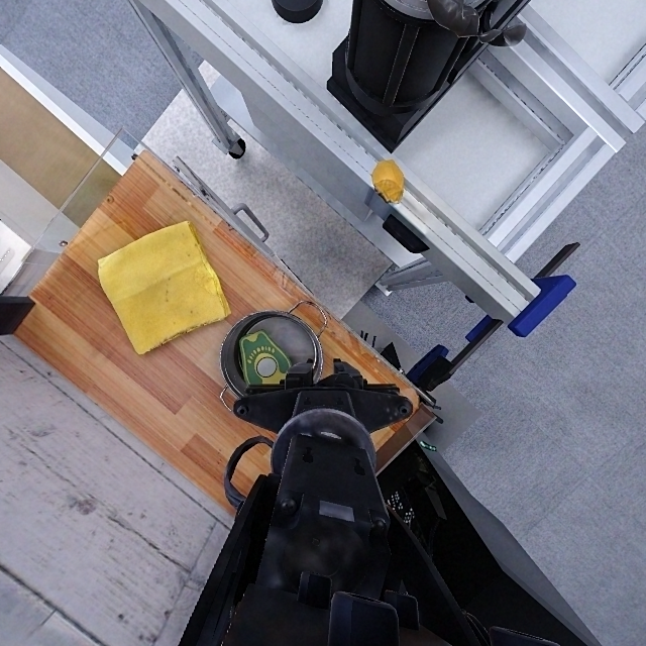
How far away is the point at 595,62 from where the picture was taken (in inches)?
10.25

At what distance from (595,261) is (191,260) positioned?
3.827ft

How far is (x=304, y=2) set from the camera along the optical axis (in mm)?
246

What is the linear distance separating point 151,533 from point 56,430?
13.1 cm

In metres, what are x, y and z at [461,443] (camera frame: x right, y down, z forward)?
(0.493, 0.428, 0.816)

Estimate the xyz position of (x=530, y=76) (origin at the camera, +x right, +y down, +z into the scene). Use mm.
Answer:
(207, -247, 229)

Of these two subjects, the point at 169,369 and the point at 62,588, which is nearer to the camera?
the point at 62,588

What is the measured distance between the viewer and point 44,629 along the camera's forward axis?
138mm

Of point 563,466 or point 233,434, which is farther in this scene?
point 563,466

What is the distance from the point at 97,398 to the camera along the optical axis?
0.259m

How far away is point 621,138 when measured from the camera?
23.0cm

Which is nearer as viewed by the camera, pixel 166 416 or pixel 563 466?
pixel 166 416

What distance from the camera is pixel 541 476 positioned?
2.707 feet

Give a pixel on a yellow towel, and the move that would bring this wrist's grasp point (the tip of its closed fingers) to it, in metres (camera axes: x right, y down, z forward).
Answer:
(153, 283), offset (-0.178, -0.085, 0.047)

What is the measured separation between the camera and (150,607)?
17.4 centimetres

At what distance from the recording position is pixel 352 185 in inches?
10.16

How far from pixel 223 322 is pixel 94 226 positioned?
16.7 cm

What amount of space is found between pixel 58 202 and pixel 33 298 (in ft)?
0.539
